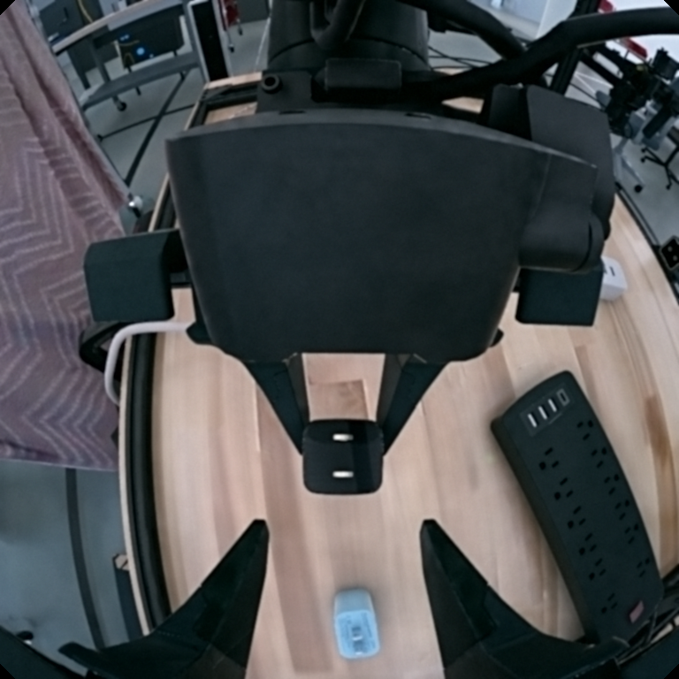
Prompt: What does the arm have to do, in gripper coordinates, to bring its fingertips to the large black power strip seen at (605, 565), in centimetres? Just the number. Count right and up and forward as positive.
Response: [23, -14, 1]

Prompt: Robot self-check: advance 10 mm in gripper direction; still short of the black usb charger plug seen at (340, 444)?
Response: Yes

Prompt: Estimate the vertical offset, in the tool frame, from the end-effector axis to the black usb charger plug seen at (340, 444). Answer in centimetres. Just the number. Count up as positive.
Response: 2

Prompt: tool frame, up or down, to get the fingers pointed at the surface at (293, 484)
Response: down

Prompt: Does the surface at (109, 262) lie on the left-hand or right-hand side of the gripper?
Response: left

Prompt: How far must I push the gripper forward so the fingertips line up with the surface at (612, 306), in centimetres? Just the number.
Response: 23

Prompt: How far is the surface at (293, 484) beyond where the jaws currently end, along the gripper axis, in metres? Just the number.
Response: 0.11

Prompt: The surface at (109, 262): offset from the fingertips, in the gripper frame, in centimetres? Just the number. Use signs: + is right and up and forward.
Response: [-7, 9, 2]

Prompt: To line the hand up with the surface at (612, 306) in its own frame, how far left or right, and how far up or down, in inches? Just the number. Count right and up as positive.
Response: [13, 1]

